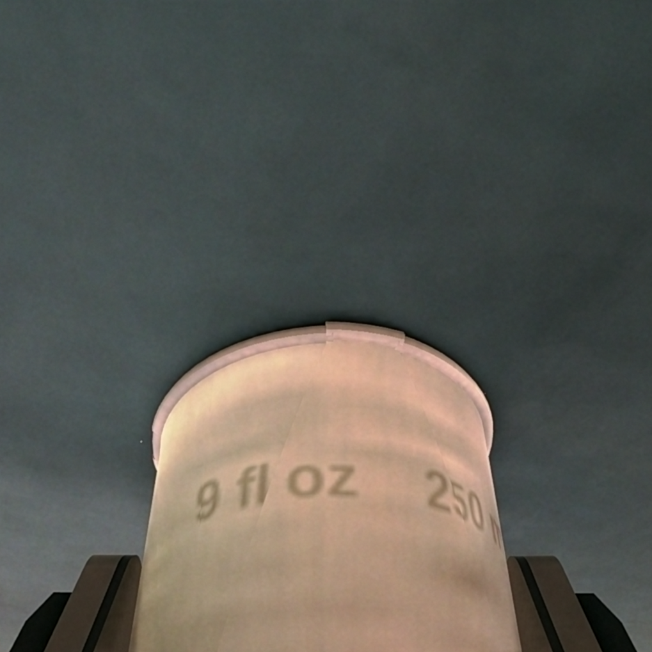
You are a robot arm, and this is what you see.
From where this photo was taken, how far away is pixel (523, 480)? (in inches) Approximately 5.0 in
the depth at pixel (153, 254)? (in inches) Approximately 3.3 in
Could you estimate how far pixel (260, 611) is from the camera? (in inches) Approximately 2.6 in
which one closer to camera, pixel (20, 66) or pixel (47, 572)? Pixel (20, 66)
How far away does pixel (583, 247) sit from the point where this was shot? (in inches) Approximately 3.3 in
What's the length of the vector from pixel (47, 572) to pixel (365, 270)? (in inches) Approximately 5.2 in
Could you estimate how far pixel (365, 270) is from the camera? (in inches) Approximately 3.4 in
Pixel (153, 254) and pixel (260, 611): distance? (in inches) Approximately 2.0 in
